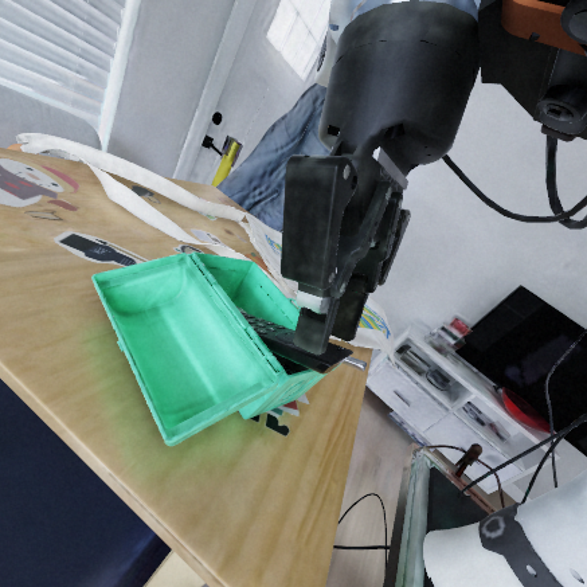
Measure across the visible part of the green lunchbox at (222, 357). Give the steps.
Physical span ≈ 14.5 cm
Opposite edges: (181, 254), (247, 418)
Span in the image = sqrt((247 - 181)^2 + (418 - 254)^2) = 177 px
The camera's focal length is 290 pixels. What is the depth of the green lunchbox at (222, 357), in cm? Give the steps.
Distance from the camera = focal length * physical span / span in the image = 290 * 14.5 / 177 = 23.8 cm
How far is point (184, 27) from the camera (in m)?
1.29
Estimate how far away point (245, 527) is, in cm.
16.2
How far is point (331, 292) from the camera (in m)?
0.16
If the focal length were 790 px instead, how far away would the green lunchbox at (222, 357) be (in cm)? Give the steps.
Distance from the camera = focal length * physical span / span in the image = 790 * 14.5 / 177 = 64.7 cm
